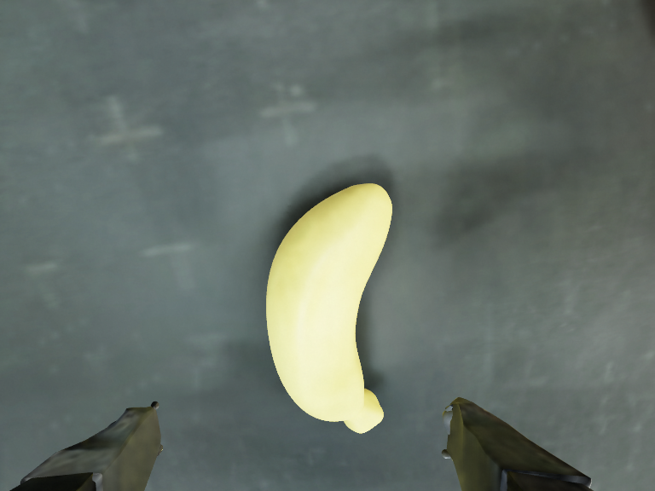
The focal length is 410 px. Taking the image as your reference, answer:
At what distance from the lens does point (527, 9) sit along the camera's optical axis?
4.30 inches

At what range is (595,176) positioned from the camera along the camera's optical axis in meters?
0.130

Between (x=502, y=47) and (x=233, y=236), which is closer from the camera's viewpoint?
(x=502, y=47)

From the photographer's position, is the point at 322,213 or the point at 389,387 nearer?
the point at 322,213

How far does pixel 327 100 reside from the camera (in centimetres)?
11.9

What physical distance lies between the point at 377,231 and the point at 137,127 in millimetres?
77

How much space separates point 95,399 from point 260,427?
0.230 feet

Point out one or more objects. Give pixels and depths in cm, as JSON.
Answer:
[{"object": "yellow banana", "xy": [320, 370], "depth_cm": 12.3}]

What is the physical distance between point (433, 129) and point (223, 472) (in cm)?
18.0

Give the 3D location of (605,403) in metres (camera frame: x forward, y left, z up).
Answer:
(0.176, -0.119, -0.068)

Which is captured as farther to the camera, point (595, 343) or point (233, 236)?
point (595, 343)

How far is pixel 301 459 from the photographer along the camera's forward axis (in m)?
0.191

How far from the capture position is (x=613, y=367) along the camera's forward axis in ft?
0.548

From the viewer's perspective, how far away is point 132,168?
0.128m

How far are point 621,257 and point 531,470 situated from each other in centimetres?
10.5

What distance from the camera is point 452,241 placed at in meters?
0.140

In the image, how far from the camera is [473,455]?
84mm

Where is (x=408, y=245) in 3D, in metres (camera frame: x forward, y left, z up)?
(0.141, -0.028, 0.000)
